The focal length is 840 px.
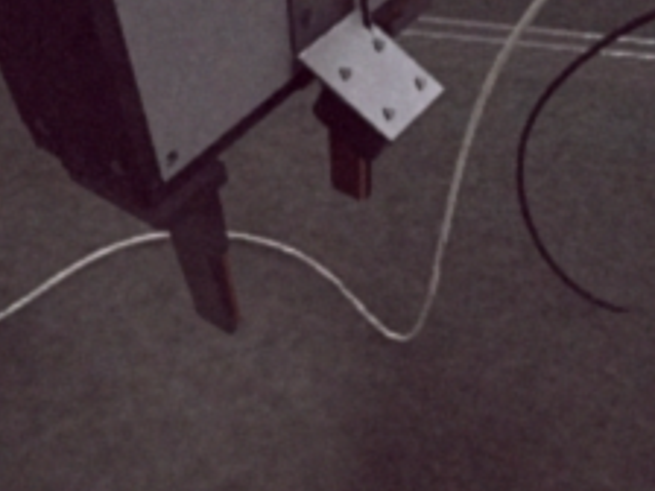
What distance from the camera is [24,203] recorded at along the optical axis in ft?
4.211

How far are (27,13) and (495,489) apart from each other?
0.870m

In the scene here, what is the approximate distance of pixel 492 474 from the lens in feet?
3.162

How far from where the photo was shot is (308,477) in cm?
96.4

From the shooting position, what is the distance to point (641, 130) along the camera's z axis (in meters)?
1.428

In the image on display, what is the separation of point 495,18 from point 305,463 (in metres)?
1.031

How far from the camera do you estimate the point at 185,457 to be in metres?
0.984

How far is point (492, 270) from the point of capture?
1.196 m

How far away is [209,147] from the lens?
0.225 m

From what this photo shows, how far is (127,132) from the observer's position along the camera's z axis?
0.199 meters

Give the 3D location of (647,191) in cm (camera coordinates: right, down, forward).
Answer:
(51.3, -8.4, 131.9)

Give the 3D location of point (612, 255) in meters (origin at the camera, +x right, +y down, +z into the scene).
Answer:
(0.424, 0.017, 1.219)

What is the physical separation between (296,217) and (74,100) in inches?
41.90

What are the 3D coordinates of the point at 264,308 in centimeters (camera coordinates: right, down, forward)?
(-8.2, 8.9, 114.5)

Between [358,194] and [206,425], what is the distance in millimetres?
729

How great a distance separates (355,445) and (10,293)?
0.512 meters

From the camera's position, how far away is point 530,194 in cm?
131.0
